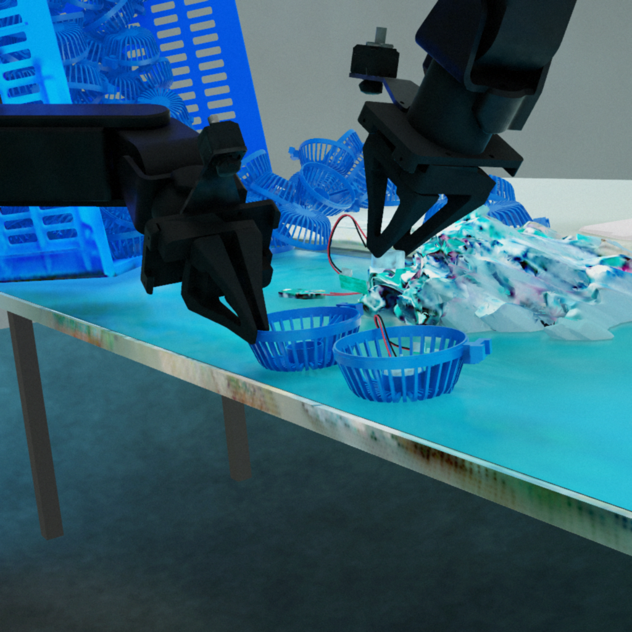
Input: Which has more distance from the camera: the spot at pixel (27, 228) or the blue fan grille at (305, 357)? Format: JSON
Output: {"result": "spot at pixel (27, 228)"}
Input: Let me know the depth of the blue plastic crate at (253, 134). Answer in millimetres. Format: JSON
Output: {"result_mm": 1547}
Input: Say how far the blue fan grille at (305, 357) is from the blue plastic crate at (253, 134). Answer in millimetres. Format: JSON
Output: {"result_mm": 878}
Input: distance camera the spot at pixel (142, 28)
Answer in millimetres. Format: JSON
Output: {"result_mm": 1498}
Input: What's the distance to the spot at pixel (24, 20) from the camera position? Answer in millimetres. Format: JSON
Output: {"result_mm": 1157}
